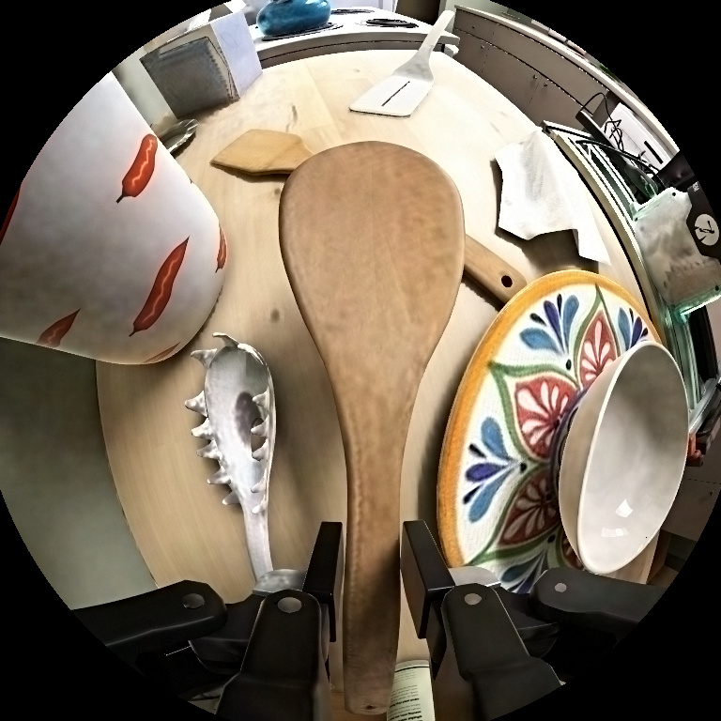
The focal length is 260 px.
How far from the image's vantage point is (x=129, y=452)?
14.5 centimetres

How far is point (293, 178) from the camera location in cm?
8.4

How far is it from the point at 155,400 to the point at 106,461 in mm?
103

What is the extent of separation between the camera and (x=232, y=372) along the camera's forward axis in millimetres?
141

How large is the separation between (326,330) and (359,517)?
0.190 ft

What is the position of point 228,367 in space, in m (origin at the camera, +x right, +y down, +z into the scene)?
(-0.077, 0.004, 0.140)

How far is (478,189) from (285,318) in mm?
180

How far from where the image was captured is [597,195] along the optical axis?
19.7 cm

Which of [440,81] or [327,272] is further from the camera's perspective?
[440,81]

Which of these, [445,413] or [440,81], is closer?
[445,413]

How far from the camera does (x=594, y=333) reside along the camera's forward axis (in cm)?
13.8

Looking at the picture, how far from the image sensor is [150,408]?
149mm

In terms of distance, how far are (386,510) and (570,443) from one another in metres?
0.105

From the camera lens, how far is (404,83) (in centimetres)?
19.2

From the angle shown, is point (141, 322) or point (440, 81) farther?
point (440, 81)

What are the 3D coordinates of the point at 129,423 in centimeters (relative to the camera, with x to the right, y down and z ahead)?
(-18.3, 5.0, 14.8)

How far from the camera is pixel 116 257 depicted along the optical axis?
69 mm
